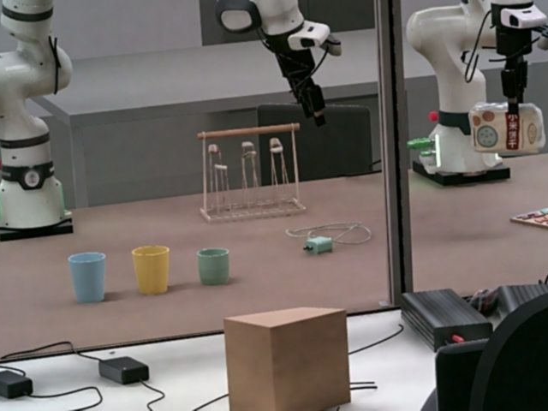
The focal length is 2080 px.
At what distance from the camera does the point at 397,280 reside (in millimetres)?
3898

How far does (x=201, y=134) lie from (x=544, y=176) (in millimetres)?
857

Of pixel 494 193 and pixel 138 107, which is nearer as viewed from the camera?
pixel 494 193

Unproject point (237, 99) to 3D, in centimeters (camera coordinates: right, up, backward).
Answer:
(-11.2, 32.6, -640.5)

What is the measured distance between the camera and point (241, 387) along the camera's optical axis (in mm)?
3332

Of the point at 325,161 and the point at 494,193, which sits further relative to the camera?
the point at 325,161

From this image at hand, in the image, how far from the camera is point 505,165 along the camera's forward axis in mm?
5125

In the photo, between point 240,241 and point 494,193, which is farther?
point 494,193

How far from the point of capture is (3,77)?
179.10 inches

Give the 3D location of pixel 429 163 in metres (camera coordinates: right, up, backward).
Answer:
(0.373, 0.102, -4.988)

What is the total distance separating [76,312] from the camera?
157.57 inches

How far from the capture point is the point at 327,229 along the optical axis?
4554mm

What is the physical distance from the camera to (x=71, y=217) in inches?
185.79

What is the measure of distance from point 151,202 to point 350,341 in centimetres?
132.3

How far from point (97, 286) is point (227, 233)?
59.0cm

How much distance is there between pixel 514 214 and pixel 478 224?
118 mm

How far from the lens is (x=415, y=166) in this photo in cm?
507.5
